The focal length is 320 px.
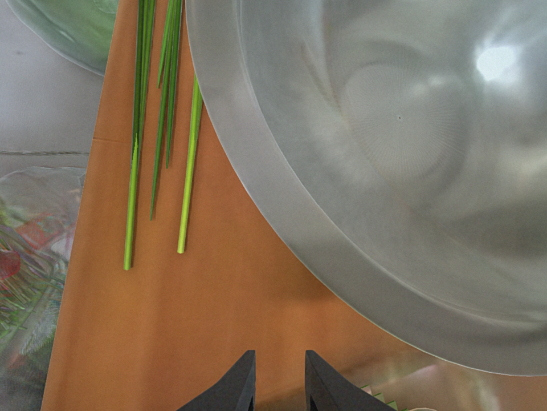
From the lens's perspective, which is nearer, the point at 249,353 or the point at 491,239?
the point at 249,353

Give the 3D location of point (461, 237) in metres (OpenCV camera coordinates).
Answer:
(0.152, 0.026, 0.256)

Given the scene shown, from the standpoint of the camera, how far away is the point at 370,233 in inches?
9.42

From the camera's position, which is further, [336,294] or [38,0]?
[38,0]

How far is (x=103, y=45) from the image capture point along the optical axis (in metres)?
0.450

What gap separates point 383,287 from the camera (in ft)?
0.429

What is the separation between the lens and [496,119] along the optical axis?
29.4 cm

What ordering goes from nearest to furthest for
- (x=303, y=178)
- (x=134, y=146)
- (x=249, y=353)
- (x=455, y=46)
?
(x=249, y=353) < (x=134, y=146) < (x=303, y=178) < (x=455, y=46)

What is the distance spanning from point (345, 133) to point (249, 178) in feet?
0.491

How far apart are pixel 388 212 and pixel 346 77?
11.5 cm

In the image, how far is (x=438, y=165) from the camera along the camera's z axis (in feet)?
0.878

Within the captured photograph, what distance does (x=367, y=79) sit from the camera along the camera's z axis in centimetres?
26.6

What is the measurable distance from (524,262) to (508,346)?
0.112 m

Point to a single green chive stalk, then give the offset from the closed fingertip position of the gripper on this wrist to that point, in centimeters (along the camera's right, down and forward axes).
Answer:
(198, 108), offset (-5.6, -12.6, 11.0)

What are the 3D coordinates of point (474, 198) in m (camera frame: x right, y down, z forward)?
(0.173, -0.006, 0.273)

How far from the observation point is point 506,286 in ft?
0.673

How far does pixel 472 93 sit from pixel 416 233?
0.152 m

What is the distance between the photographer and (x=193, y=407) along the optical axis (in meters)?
0.064
